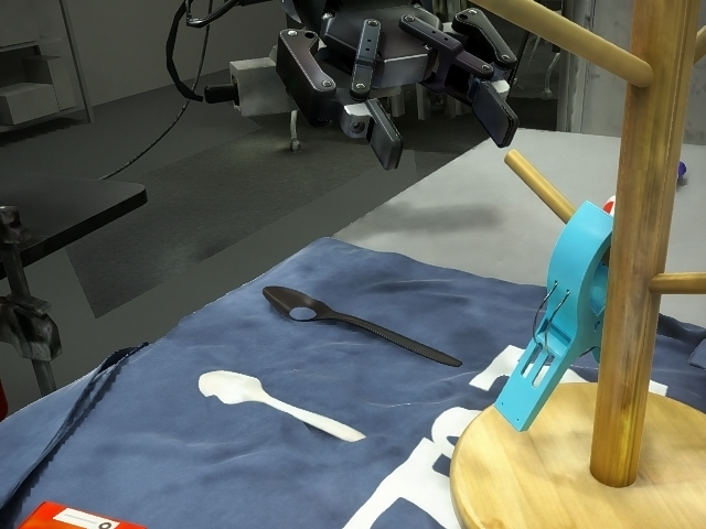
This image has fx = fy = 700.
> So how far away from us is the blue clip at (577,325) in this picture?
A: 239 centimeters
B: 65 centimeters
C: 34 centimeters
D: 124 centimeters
C
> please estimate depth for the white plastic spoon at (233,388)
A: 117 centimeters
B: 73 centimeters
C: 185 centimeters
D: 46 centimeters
D
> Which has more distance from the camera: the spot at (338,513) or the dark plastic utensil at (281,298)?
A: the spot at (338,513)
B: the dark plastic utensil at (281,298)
B
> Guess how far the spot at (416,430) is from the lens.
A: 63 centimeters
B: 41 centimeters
B
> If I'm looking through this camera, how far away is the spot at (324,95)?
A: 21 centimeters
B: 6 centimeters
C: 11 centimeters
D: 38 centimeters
D
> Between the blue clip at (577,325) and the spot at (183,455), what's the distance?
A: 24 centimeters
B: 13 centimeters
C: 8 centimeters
A
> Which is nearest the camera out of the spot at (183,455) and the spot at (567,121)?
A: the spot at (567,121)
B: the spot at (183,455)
B
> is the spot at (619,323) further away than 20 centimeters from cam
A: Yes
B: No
A
